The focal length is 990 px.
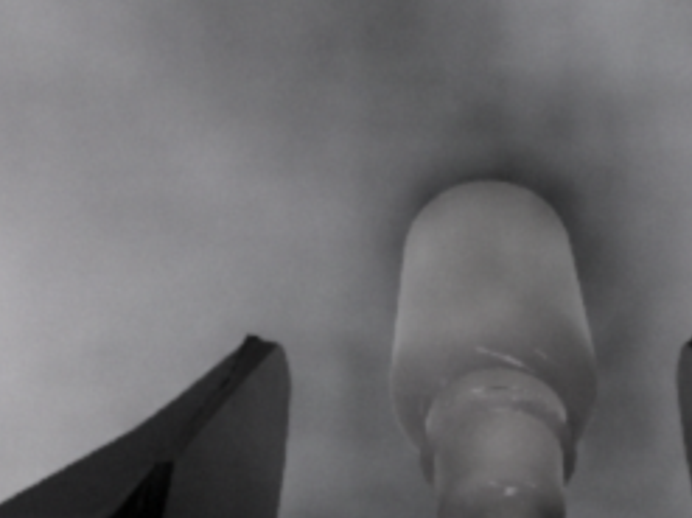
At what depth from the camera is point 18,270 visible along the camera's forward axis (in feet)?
0.64

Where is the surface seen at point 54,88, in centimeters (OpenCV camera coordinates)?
(-4.9, -2.9, 17.7)

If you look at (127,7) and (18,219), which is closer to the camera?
(127,7)

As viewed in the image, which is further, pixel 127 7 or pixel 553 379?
pixel 127 7

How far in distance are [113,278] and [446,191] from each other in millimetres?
65

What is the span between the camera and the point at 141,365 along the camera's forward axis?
0.661ft

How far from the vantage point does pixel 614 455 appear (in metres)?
0.20

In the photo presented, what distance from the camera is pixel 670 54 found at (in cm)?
16.2

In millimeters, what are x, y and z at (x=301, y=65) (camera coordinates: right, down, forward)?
(-7, -33, 170)

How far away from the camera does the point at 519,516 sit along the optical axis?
11.3cm

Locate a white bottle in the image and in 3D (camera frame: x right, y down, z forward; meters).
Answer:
(469, 245), at (0.019, -0.002, 0.153)

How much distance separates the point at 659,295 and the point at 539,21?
2.28 inches

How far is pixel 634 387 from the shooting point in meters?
0.19

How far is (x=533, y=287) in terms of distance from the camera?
14.1cm

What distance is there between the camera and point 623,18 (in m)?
0.16

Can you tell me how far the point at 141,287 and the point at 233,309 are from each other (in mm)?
18

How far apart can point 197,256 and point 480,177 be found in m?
0.06
